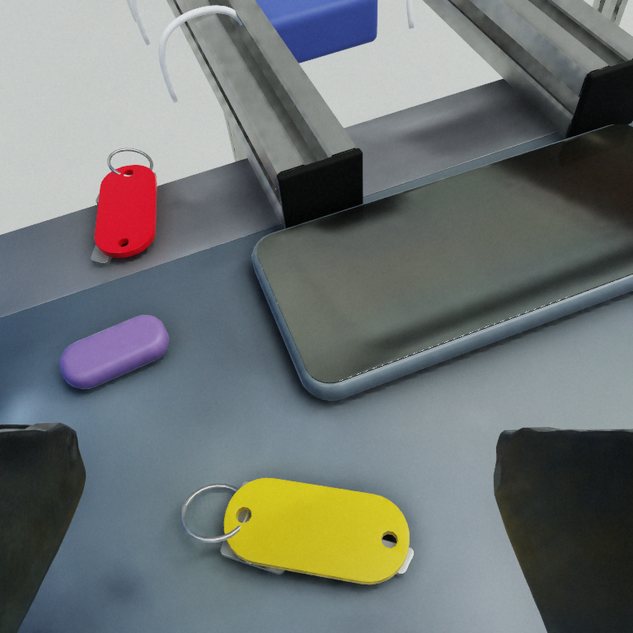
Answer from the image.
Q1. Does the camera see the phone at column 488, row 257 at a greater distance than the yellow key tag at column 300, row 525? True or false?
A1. true

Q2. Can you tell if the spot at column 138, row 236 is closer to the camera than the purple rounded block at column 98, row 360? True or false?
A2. false

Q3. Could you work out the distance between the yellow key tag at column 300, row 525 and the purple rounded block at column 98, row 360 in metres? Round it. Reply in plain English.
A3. About 0.08 m apart.

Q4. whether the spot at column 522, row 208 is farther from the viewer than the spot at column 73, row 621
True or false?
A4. true

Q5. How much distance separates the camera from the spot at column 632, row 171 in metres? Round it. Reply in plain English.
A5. About 0.21 m.

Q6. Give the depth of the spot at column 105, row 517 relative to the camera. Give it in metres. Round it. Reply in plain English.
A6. That's 0.16 m.

